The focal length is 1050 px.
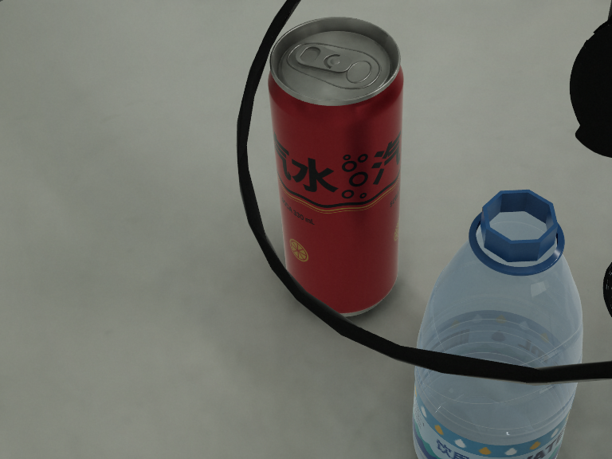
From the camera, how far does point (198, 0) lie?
0.705 metres

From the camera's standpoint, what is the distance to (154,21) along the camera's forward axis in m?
0.692

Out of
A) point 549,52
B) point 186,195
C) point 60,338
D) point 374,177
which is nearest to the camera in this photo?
point 374,177

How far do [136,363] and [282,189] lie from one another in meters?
0.118

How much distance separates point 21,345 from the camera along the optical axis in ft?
1.726

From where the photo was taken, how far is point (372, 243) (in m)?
0.484

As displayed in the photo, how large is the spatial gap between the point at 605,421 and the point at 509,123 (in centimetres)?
20.0

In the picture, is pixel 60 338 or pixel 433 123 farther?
pixel 433 123

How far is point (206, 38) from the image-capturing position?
678 millimetres

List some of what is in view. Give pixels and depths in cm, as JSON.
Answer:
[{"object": "red soda can", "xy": [316, 77], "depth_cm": 43.0}]

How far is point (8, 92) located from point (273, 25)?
10.90 inches

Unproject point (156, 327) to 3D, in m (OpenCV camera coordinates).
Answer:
(-0.075, 0.050, 0.529)

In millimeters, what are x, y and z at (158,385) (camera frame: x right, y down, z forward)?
(-71, 75, 507)

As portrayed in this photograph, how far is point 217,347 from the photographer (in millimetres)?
520

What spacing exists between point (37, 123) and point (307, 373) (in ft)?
0.802

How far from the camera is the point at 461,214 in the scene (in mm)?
569

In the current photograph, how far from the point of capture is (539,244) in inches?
13.76

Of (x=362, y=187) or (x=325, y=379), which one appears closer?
(x=362, y=187)
